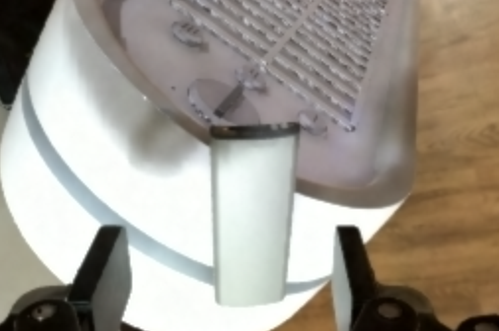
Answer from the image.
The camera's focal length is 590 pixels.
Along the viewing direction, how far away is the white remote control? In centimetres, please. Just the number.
23
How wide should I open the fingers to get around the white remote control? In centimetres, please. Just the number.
3
